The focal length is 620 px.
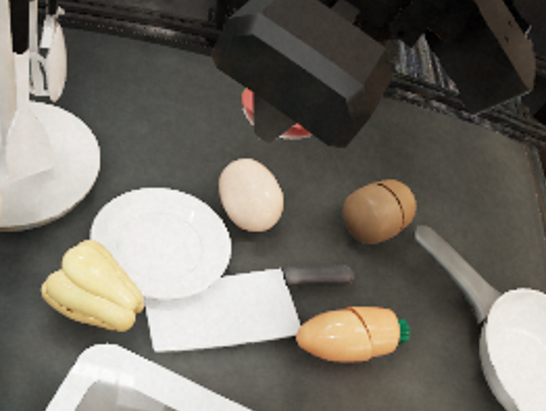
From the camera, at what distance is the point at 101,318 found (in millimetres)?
359

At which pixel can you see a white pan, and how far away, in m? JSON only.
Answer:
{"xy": [538, 384], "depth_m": 0.451}

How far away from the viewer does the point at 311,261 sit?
1.539 ft

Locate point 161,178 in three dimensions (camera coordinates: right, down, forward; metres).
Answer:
(-0.087, -0.022, 0.485)

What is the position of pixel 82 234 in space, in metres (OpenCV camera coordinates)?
(-0.136, 0.019, 0.431)

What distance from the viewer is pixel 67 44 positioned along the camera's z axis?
572 mm

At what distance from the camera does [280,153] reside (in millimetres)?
539

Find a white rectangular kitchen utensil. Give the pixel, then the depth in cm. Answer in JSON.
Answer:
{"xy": [190, 320], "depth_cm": 40.3}

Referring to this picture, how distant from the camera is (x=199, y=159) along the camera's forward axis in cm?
50.9

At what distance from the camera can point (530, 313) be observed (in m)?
0.48

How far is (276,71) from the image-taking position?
0.726ft

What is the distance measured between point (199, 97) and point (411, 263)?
237 millimetres

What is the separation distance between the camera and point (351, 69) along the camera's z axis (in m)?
0.22
